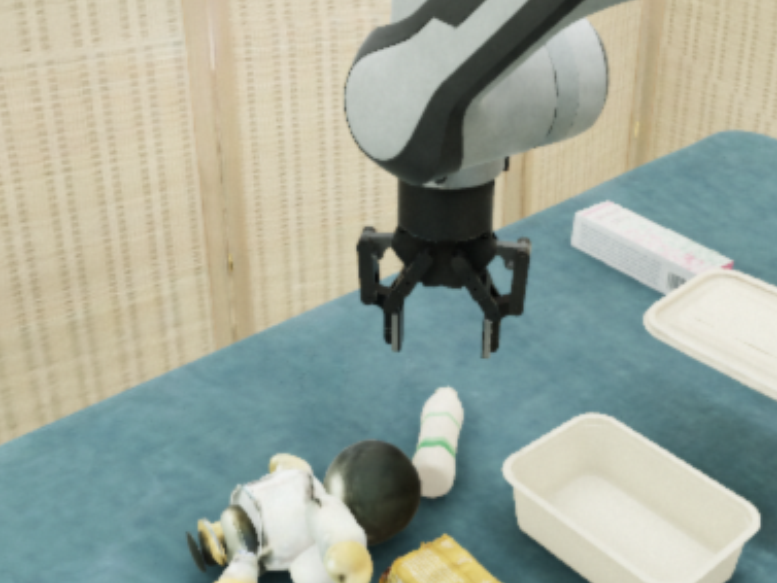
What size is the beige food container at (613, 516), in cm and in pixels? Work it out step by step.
Real span ≈ 18.1 cm
Edges: (534, 441), (723, 582)
Span in the image = √((723 - 534)² + (582 - 441)²) = 236 px
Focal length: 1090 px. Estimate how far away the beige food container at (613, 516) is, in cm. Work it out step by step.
Distance from the camera = focal length · real span / span in the image = 1090 · 18.1 / 236 = 83.6 cm
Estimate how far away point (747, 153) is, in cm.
159.5
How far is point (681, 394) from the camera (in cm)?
104.7
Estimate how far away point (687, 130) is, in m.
2.216
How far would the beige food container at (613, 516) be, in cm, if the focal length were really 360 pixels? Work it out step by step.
Distance from the camera = focal length · real span / span in the image = 360 · 18.1 / 236 = 27.6 cm
